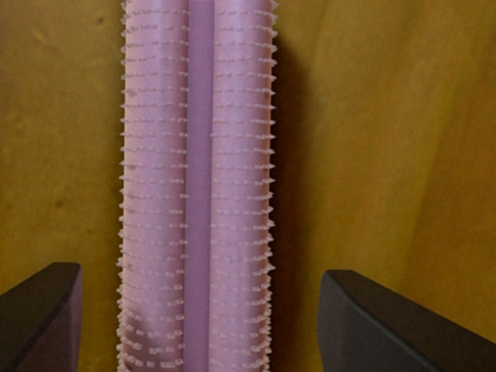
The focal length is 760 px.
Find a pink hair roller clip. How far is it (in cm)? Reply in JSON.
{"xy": [179, 241], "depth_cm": 11.9}
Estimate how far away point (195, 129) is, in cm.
12.0
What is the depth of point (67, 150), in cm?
14.1
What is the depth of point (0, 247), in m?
0.142
